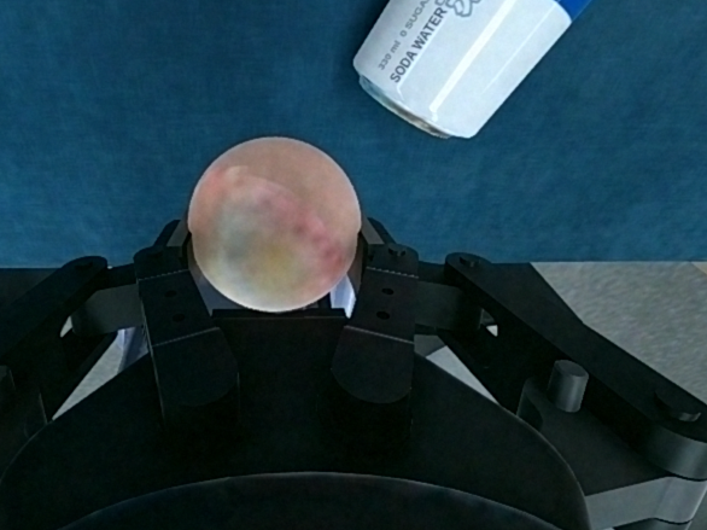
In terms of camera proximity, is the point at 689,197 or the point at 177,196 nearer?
the point at 177,196

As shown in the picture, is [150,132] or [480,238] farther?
[480,238]

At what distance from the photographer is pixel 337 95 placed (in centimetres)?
19.9

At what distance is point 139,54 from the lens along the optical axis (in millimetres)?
155

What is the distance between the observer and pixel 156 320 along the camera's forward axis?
0.229 feet

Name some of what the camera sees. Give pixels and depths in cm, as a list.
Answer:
- pink ball (294, 233): 10.8 cm

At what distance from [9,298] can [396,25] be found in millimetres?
365

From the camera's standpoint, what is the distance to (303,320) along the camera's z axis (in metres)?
0.086

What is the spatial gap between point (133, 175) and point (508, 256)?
10.85 inches

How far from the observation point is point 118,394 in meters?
0.062

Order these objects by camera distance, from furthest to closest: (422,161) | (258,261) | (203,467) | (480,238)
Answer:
(480,238), (422,161), (258,261), (203,467)

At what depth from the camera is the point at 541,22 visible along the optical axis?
136 mm

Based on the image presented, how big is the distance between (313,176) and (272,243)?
24 mm

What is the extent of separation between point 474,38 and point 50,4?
19.2 centimetres

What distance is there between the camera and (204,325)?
0.071 meters

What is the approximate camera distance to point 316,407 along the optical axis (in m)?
0.067

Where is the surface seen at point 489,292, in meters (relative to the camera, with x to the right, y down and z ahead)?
(0.029, 0.004, 0.104)

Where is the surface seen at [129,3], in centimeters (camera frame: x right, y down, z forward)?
(-10.8, -12.7, 13.8)
